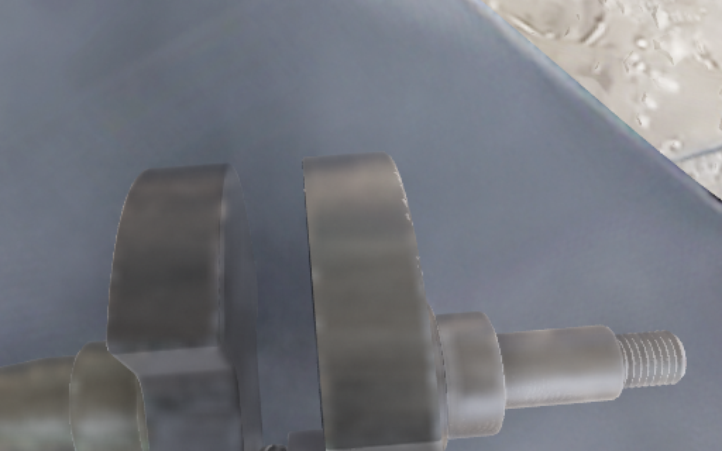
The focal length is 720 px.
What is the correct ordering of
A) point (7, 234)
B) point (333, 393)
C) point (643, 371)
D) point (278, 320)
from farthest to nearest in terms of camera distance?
point (278, 320) > point (7, 234) > point (643, 371) > point (333, 393)

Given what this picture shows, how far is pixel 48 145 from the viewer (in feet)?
0.611

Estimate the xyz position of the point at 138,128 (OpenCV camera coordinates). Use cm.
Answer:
(-6.1, -2.7, 19.6)

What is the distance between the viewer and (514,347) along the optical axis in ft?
0.494

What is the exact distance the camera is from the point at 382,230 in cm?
11.7

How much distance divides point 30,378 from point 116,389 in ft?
0.063

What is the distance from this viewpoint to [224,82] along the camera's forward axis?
20.5 cm

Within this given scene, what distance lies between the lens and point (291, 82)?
0.694 feet

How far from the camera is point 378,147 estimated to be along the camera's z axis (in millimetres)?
218

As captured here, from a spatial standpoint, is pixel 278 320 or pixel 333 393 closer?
pixel 333 393

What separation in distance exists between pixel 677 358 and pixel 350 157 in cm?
8.1

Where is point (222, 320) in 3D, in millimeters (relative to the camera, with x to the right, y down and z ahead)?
(-22, 15, 112)

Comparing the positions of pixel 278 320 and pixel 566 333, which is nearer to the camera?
pixel 566 333

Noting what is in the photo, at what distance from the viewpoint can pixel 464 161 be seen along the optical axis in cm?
22.3

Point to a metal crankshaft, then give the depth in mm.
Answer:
(451, 381), 142 mm

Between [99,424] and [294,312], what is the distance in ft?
0.259

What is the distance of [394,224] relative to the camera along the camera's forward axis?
11.8cm

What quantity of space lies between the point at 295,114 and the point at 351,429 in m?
0.126
